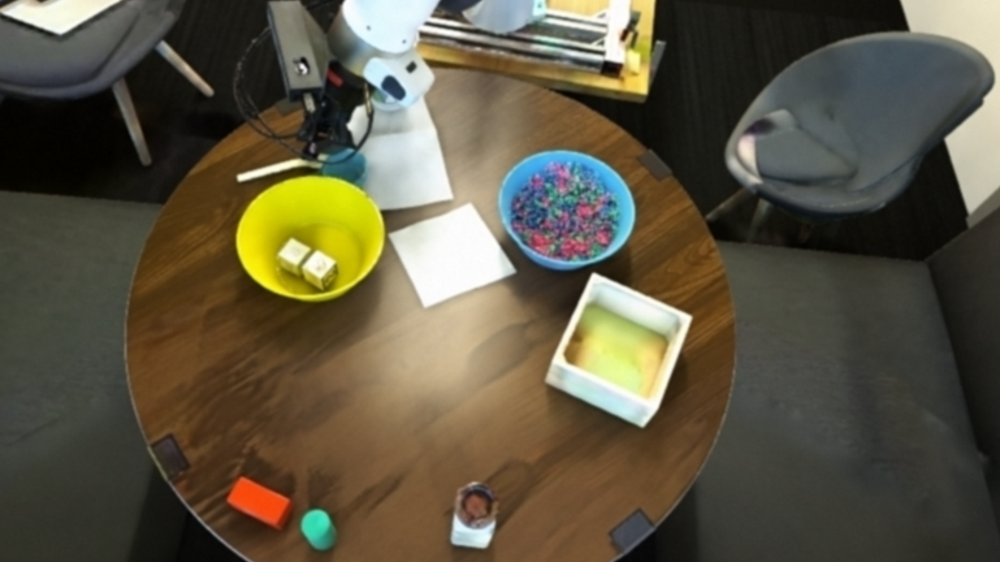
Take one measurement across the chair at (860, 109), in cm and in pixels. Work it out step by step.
Real span: about 62.5 cm
Endpoints: (747, 233), (931, 33)
Span in the image = sqrt((931 - 747)^2 + (233 - 33)^2) = 272 px
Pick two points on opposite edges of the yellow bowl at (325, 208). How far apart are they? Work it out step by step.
Real span: about 17.1 cm
Endpoints: (262, 284), (358, 188)
Span in the image = sqrt((358 - 262)^2 + (284 - 188)^2) = 136 px
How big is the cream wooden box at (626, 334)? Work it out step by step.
Real span: about 14.6 cm
Endpoints: (595, 405), (644, 295)
Span in the image = sqrt((644 - 595)^2 + (405 - 295)^2) = 120 px
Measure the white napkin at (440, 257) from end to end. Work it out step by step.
Real span: about 12.5 cm
Endpoints: (407, 270), (494, 237)
Span in the image = sqrt((494 - 407)^2 + (270 - 237)^2) = 93 px
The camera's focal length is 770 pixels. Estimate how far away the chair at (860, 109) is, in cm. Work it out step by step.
Depth = focal length * real span / span in the image = 770 * 62.5 / 272 = 176.9 cm
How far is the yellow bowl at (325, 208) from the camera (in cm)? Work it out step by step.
Depth = focal length * real span / span in the image = 770 * 17.1 / 136 = 96.8 cm
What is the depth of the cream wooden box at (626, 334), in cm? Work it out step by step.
Depth = focal length * real span / span in the image = 770 * 14.6 / 120 = 93.7 cm
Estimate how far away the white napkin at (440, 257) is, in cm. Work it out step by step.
Depth = focal length * real span / span in the image = 770 * 12.5 / 93 = 103.5 cm
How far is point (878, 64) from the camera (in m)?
1.742
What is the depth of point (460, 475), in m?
0.880
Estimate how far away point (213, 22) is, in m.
2.608
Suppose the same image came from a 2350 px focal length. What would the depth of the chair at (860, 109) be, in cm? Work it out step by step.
Depth = focal length * real span / span in the image = 2350 * 62.5 / 272 = 540.0 cm
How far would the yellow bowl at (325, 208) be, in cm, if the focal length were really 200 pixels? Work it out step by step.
Depth = focal length * real span / span in the image = 200 * 17.1 / 136 = 25.1 cm
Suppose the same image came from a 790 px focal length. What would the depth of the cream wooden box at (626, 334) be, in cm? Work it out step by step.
Depth = focal length * real span / span in the image = 790 * 14.6 / 120 = 96.1 cm
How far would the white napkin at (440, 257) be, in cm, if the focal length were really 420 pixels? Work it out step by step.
Depth = focal length * real span / span in the image = 420 * 12.5 / 93 = 56.5 cm
